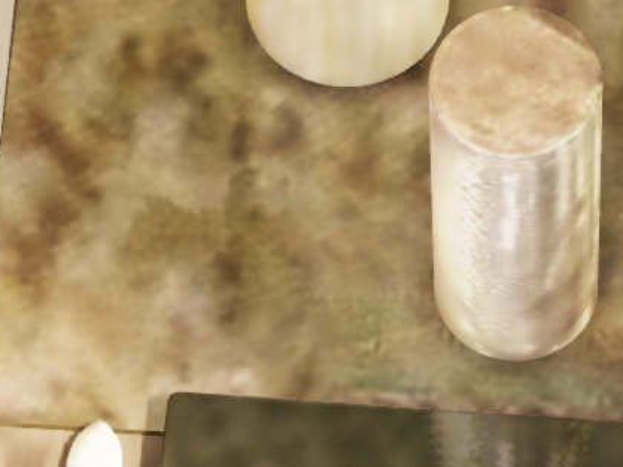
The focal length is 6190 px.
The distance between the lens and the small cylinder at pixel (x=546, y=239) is 1078 millimetres.
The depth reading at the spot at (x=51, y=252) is 1133 millimetres.
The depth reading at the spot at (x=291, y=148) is 1141 millimetres.
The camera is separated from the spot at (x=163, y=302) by 1128 millimetres.
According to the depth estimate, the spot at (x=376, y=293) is 1127 millimetres from the camera.
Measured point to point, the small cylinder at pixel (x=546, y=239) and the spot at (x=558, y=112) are 33 millimetres apart.
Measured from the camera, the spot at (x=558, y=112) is 1053 millimetres away.
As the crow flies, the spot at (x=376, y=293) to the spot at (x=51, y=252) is 60 millimetres.
